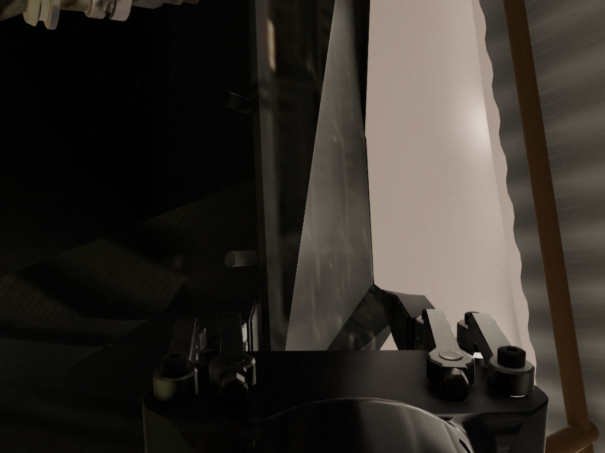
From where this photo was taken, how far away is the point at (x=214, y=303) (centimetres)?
I'd estimate 34.8 centimetres.
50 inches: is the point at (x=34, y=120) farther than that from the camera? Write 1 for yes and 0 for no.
0
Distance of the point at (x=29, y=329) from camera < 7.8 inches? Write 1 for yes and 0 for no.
0
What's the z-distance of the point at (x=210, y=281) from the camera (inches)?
About 13.7 inches from the camera.
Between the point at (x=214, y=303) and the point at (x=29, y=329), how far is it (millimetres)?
They're about 146 millimetres apart.
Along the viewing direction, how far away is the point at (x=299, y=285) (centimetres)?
That's 22.3 centimetres.
